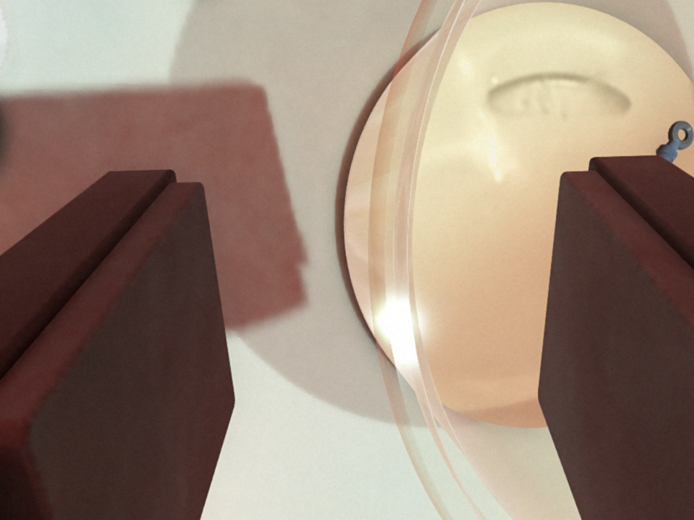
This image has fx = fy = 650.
How far does the camera sit from the spot at column 589, row 144? [inches] A rough figure will do.
Answer:
Approximately 6 inches
Estimate how far from the lens the spot at column 629, row 65 is. [inches] A rough figure will do.
Answer:
Approximately 6 inches
Depth to the spot at column 526, row 225, please. [inches] A rough figure will do.
Answer:
Approximately 6 inches
What's the range from the camera to the spot at column 434, row 348? [inches] A rough figure will do.
Answer:
Approximately 6 inches
Estimate depth: the spot at column 464, row 111. [inches] A rough figure will do.
Answer:
Approximately 6 inches
distance from the spot at column 526, row 225 to the spot at column 589, row 144? [inches] A rough figure will do.
Answer:
Approximately 1 inch
Depth estimate for the spot at column 548, row 180, please. [inches] A rough figure will do.
Answer:
Approximately 6 inches
